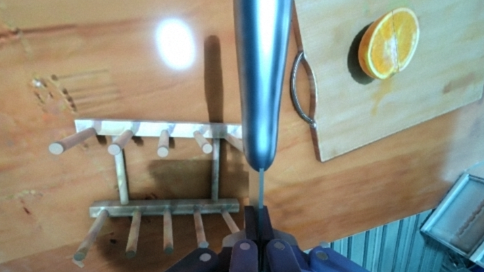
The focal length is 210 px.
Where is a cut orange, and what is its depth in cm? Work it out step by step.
Position in the image: (370, 50)
Endpoints: (374, 22), (380, 79)
Size in pixels = sqrt((380 - 374)**2 + (79 - 22)**2) = 57 px
Physical size ~ 6.9 cm
Depth = focal length * physical size / size in pixels = 210 * 6.9 / 57 = 25.4 cm
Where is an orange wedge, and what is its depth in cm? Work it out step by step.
Position in the image: (405, 32)
Endpoints: (404, 6), (410, 59)
Size in pixels = sqrt((410 - 404)**2 + (59 - 6)**2) = 53 px
Physical size ~ 6.5 cm
Depth = focal length * physical size / size in pixels = 210 * 6.5 / 53 = 25.8 cm
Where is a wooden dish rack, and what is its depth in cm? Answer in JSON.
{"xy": [118, 130], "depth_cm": 26.4}
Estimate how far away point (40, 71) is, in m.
0.24
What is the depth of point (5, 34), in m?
0.23
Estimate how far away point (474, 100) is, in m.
0.39
